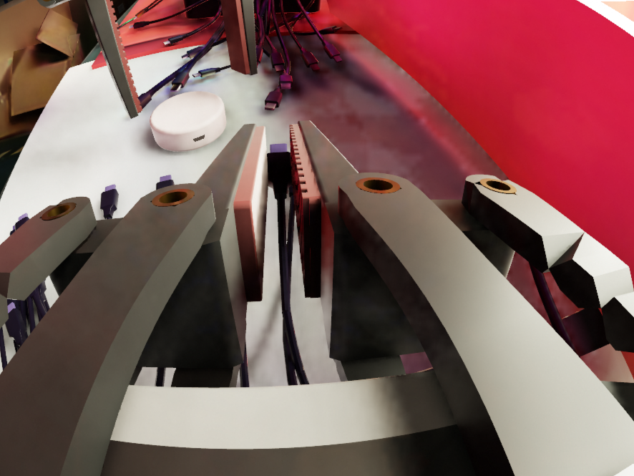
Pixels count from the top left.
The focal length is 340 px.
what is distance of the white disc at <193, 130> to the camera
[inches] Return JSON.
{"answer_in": 7.2}

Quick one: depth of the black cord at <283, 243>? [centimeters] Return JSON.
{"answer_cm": 10.9}

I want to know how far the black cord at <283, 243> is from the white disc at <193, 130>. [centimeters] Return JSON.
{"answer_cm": 11.7}

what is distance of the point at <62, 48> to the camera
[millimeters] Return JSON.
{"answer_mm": 1042}

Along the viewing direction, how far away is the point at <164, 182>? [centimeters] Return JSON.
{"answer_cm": 17.1}

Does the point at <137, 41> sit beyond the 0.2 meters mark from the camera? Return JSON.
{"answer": true}

